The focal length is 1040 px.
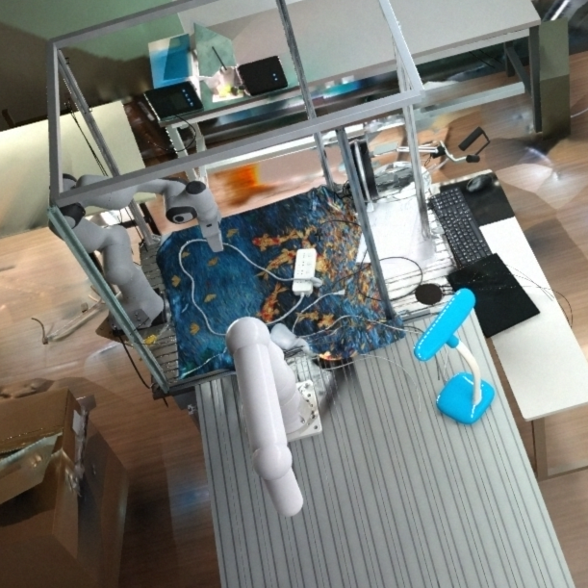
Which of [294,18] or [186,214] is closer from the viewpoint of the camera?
[186,214]

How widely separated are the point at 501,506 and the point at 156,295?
1.566 meters

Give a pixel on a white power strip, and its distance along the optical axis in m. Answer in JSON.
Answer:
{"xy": [304, 262], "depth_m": 4.065}

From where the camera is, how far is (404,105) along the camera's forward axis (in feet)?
9.840

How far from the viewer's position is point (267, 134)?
9.901 ft

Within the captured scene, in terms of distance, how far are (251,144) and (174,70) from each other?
85.32 inches

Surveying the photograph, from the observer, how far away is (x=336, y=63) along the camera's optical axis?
4.797m

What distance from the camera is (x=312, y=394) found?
361.7cm

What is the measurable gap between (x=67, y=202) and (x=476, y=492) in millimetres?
1537

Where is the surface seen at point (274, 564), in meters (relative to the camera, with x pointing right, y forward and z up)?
(-0.061, 3.280, -0.852)

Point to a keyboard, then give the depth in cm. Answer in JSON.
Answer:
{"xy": [472, 248], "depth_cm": 395.0}

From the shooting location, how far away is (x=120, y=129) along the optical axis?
500.3 centimetres

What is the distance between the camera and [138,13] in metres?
3.529

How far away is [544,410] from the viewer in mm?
3488

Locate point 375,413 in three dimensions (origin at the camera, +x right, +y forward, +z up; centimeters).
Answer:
(27.7, 352.6, -40.4)

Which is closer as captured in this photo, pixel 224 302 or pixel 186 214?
pixel 186 214

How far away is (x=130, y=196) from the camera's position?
3576mm

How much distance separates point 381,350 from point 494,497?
26.96 inches

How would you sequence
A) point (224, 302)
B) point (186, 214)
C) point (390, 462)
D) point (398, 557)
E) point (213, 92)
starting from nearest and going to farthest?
point (398, 557), point (390, 462), point (186, 214), point (224, 302), point (213, 92)
